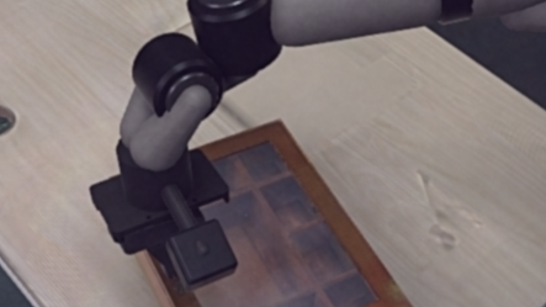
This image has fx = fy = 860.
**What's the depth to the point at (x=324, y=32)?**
~0.630 m

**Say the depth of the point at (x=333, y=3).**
~0.618 m

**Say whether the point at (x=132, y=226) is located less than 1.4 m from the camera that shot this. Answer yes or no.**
Yes

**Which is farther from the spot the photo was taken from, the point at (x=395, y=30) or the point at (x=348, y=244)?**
The point at (x=348, y=244)

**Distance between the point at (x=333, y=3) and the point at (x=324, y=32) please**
~0.023 m

